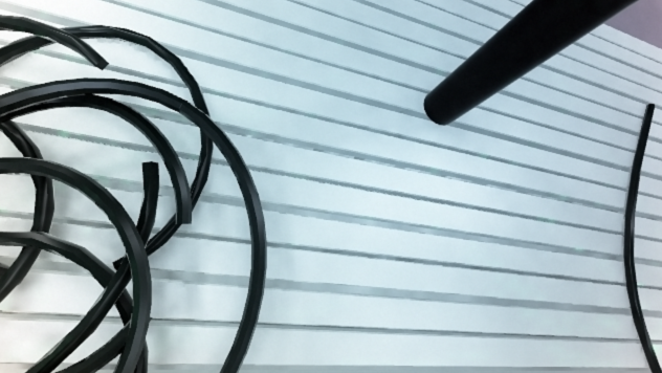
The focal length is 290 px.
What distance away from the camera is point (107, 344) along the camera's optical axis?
0.10 meters

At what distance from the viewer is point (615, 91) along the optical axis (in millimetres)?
283

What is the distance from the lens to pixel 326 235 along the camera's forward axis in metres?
0.16

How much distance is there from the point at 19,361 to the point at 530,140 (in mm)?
324

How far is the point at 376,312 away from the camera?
0.16 metres

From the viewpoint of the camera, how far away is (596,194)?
238 millimetres

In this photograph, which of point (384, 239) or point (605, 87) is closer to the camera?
point (384, 239)

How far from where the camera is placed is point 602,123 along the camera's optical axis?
0.27 meters

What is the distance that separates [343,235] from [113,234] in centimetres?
11.3

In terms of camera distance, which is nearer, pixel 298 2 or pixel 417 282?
pixel 417 282

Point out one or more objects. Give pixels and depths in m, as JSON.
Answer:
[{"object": "black cables", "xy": [216, 135], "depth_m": 0.113}]

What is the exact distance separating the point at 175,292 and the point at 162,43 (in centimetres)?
13.4

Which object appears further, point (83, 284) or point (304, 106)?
point (304, 106)

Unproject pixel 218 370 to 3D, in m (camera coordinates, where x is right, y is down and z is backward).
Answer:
(-0.055, 0.090, -0.140)

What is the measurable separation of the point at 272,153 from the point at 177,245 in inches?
2.68

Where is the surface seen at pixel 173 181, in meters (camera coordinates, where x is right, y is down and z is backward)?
(-0.065, -0.002, -0.118)

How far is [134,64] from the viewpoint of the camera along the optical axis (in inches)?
6.04

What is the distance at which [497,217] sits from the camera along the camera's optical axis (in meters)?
0.20
